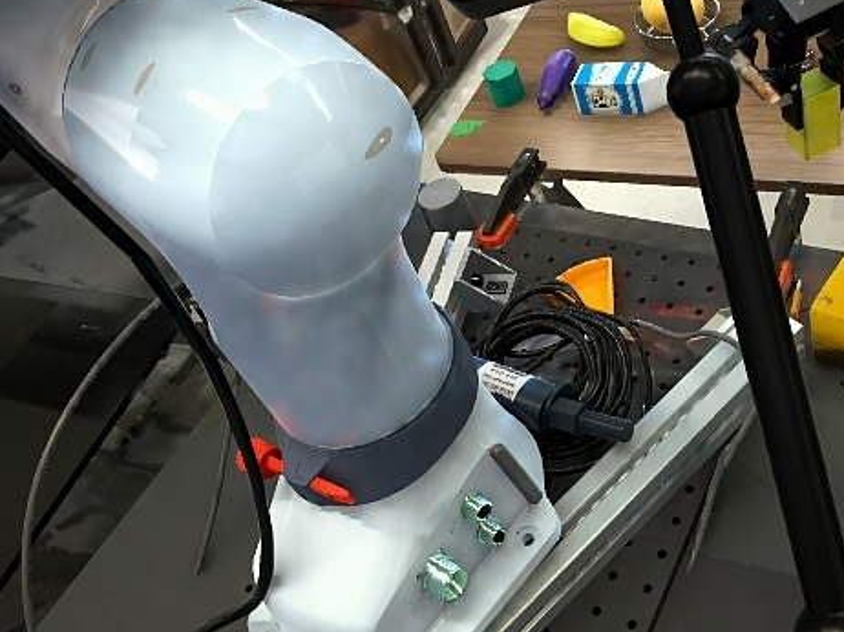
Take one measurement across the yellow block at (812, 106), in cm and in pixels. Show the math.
Actual size ≈ 6.7 cm
Edges: (811, 69), (814, 158)
Size in pixels = √((814 - 811)² + (158 - 69)²) = 89 px
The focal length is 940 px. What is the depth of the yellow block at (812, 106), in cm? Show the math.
Depth = focal length · actual size / size in pixels = 940 · 6.7 / 89 = 70.8 cm
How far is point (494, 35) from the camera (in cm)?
256.7
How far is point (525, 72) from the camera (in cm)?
114.0
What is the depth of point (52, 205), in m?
1.621
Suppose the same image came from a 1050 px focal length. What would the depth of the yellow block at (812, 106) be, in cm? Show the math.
Depth = focal length · actual size / size in pixels = 1050 · 6.7 / 89 = 79.0 cm
